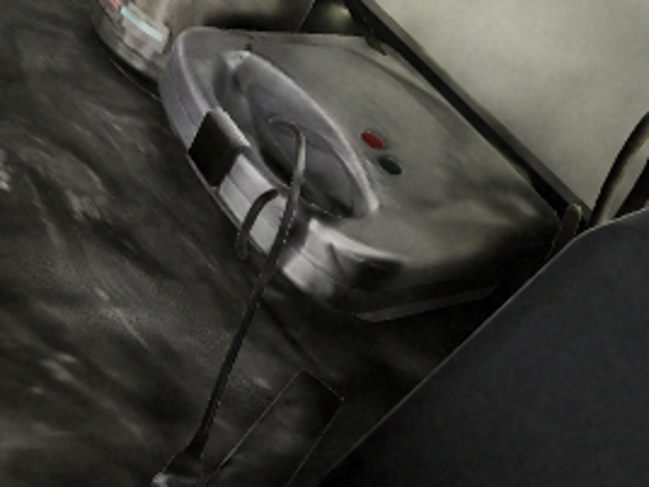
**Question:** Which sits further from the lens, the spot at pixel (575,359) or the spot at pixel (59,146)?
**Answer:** the spot at pixel (59,146)

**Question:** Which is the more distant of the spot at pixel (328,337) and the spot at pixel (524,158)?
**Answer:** the spot at pixel (524,158)

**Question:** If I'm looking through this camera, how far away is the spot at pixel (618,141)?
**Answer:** 20.7in

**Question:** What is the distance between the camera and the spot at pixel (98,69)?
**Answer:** 21.7in

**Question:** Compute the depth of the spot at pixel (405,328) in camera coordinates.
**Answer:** 19.8in

